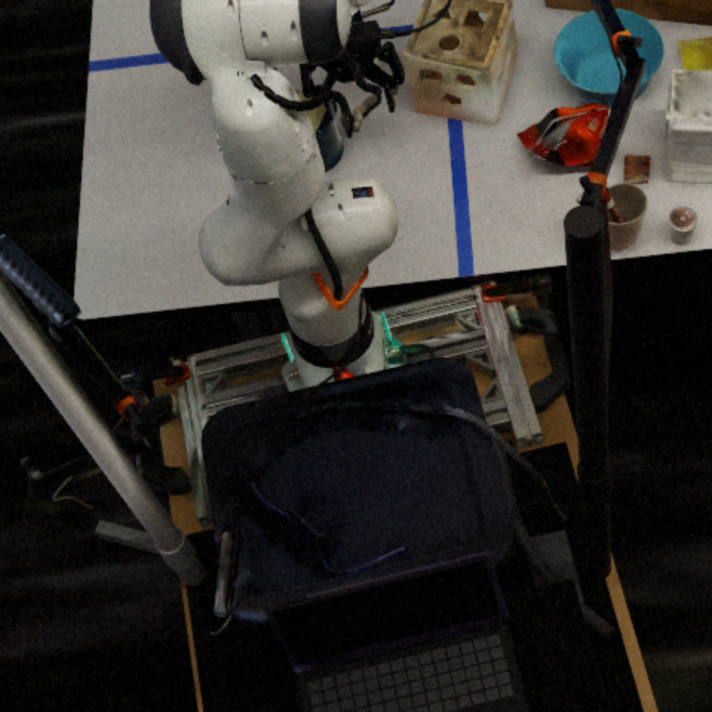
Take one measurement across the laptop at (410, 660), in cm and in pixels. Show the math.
True size ~ 26.9 cm
Endpoints: (298, 690), (510, 635)
Apparent size = sqrt((510 - 298)**2 + (690 - 635)**2) = 219 px
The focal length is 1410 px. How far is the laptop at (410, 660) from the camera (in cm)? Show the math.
Depth = focal length * true size / apparent size = 1410 * 26.9 / 219 = 173.2 cm
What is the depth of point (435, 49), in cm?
221.4
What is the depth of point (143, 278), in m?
2.218
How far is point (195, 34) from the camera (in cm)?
151.6
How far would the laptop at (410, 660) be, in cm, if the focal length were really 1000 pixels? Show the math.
Depth = focal length * true size / apparent size = 1000 * 26.9 / 219 = 122.8 cm
